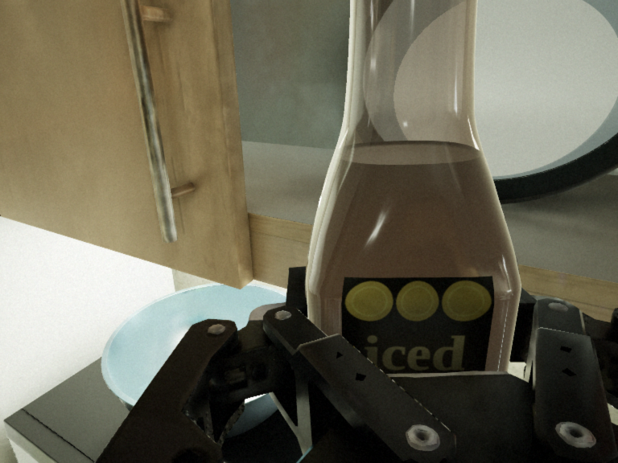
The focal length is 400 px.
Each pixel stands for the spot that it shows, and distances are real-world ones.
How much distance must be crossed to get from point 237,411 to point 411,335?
2.13 inches

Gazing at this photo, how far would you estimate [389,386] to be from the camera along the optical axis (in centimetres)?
8.0

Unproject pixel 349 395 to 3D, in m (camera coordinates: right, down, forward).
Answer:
(0.008, 0.032, 0.078)

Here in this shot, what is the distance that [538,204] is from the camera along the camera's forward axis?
0.351 metres

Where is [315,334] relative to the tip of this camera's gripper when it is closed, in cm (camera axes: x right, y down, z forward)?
(-3.2, 0.8, -6.3)

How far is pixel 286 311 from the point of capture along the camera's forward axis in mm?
118

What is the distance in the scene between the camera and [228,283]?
358 mm

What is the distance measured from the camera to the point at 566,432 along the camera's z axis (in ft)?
0.222

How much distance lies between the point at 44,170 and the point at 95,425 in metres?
0.382

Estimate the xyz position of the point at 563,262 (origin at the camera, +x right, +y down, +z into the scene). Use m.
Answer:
(0.159, 0.019, 0.251)

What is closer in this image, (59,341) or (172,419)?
(172,419)

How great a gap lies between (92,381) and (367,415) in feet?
2.421

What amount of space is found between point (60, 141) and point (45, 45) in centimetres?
9.0

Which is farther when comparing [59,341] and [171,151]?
[59,341]

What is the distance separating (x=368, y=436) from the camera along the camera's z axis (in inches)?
2.86

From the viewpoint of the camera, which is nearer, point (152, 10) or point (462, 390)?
point (462, 390)

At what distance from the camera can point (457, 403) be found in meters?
0.085

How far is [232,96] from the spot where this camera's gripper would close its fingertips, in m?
0.200

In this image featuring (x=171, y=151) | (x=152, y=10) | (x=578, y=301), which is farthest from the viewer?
(x=171, y=151)

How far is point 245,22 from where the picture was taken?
58.5 cm

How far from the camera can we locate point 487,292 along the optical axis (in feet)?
0.360

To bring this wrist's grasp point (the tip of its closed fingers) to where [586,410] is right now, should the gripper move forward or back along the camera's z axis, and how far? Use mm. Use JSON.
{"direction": "back", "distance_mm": 97}

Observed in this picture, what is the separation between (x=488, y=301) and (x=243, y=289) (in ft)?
2.094

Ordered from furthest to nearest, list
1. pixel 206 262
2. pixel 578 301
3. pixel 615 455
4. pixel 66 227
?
pixel 66 227 > pixel 206 262 > pixel 578 301 > pixel 615 455

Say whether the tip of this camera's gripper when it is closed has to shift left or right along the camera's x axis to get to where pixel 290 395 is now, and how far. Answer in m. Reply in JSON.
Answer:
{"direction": "left", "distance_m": 0.038}

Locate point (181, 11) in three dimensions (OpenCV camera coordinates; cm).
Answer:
(-8.9, -15.4, 28.2)

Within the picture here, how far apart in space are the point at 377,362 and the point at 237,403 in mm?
42
